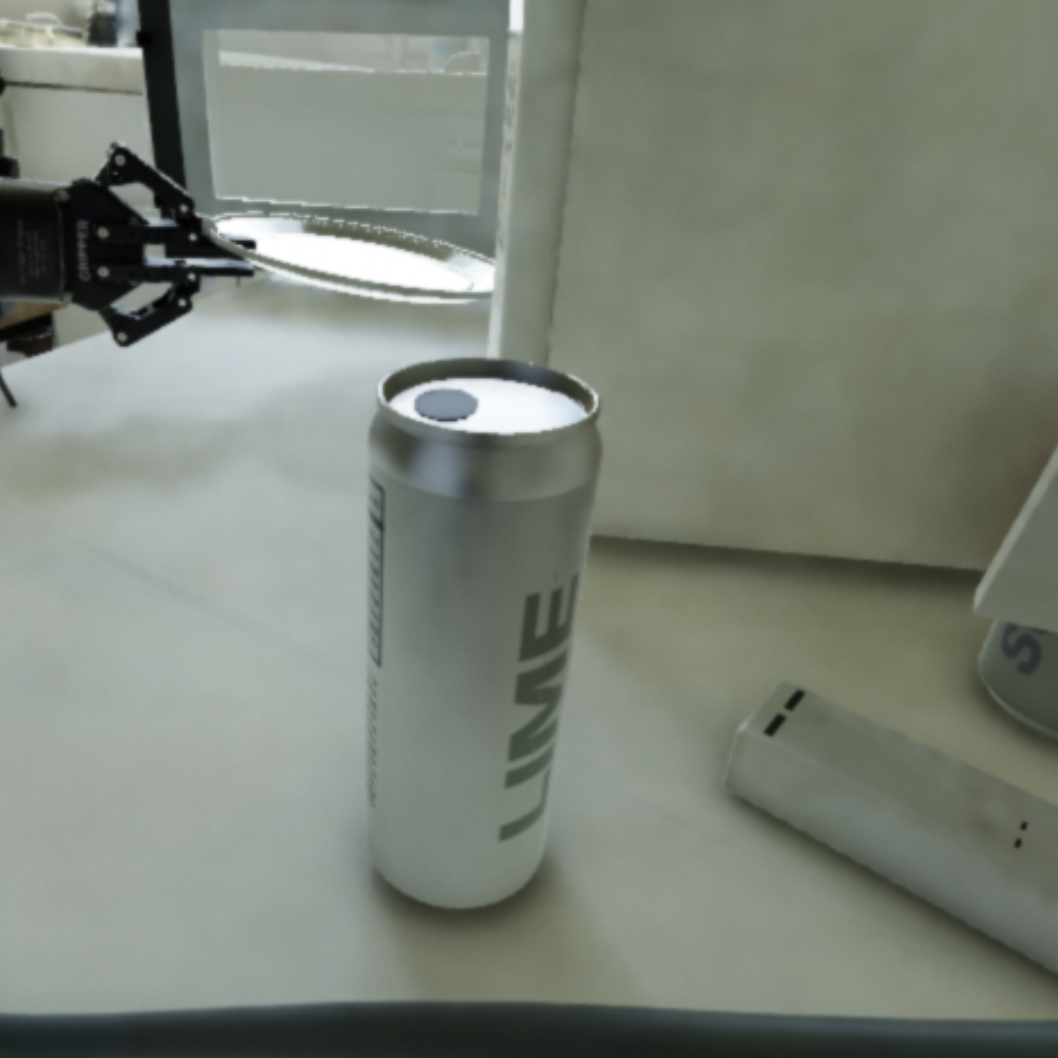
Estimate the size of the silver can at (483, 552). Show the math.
Actual span: about 15.7 cm
Endpoints: (480, 905), (485, 358)
Apparent span = sqrt((485 - 480)^2 + (905 - 358)^2) = 547 px
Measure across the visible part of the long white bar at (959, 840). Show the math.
Actual span: about 4.7 cm
Endpoints: (927, 899), (995, 777)
Apparent span = sqrt((995 - 927)^2 + (899 - 777)^2) = 140 px
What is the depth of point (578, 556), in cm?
21.1
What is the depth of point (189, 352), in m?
0.729
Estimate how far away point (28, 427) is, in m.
0.576
